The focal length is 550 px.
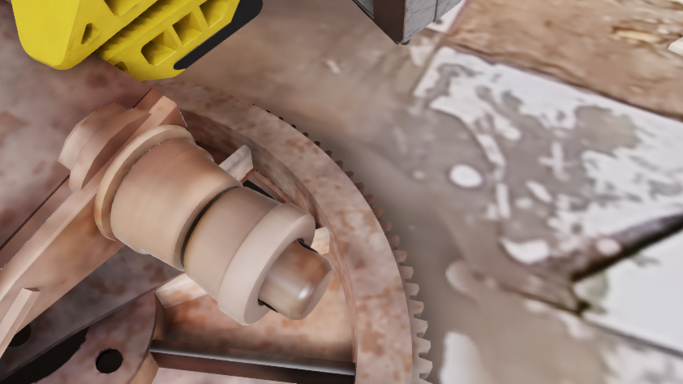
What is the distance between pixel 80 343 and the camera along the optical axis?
0.214m

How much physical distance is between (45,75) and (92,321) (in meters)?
0.097

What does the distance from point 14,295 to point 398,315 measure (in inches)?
5.51

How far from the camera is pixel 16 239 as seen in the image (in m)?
0.138

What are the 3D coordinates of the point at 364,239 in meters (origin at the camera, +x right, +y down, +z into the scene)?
(0.010, 0.022, 0.248)

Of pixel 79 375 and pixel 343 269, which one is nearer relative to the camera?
pixel 79 375

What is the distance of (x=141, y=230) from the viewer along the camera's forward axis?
14.5 cm

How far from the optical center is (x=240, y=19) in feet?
0.642

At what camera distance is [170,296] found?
238 mm

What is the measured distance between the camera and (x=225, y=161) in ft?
0.923

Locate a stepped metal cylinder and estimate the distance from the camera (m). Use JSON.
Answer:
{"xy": [217, 254], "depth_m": 0.137}

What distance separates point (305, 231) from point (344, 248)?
3.83 inches

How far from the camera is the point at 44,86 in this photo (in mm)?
156

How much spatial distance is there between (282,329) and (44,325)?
9.3cm

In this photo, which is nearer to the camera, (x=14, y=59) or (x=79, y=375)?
(x=14, y=59)

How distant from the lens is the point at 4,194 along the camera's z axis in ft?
0.465

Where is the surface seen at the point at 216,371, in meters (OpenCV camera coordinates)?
(-0.051, 0.073, 0.223)

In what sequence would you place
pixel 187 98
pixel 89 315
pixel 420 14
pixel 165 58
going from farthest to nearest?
1. pixel 187 98
2. pixel 89 315
3. pixel 165 58
4. pixel 420 14
